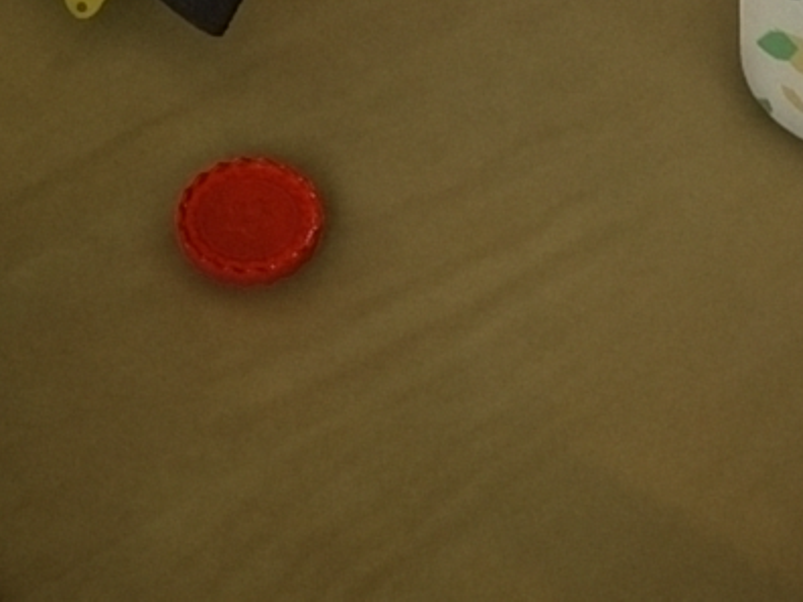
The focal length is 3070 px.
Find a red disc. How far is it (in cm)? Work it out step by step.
Position in the image: (244, 226)
Edge pixels: (176, 221), (322, 221)
Size in the image = 322 − 176 = 146 px
Actual size ≈ 3.2 cm
Depth = focal length × actual size ÷ size in the image = 3070 × 3.2 ÷ 146 = 67.3 cm
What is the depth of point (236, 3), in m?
0.68
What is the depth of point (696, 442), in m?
0.64
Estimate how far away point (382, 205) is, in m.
0.68
